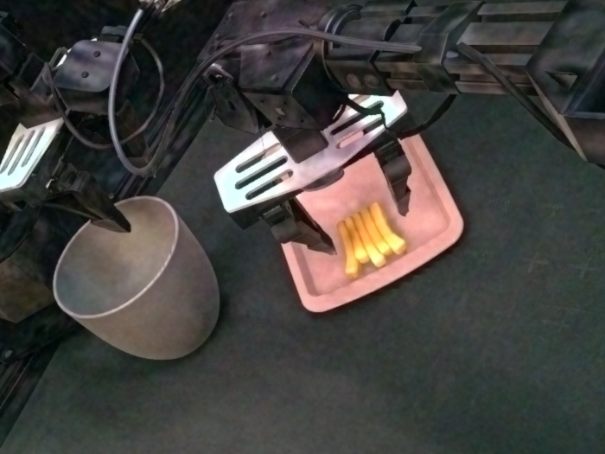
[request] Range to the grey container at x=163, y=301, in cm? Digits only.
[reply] 75
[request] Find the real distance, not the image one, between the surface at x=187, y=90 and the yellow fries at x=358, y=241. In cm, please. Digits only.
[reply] 29
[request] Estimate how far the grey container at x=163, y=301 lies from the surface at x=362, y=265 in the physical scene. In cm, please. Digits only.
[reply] 17
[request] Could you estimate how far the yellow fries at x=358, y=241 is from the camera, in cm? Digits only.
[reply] 80
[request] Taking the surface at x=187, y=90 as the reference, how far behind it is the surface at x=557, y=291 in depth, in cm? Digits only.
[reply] 16
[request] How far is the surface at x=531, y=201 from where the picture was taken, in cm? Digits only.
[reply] 76
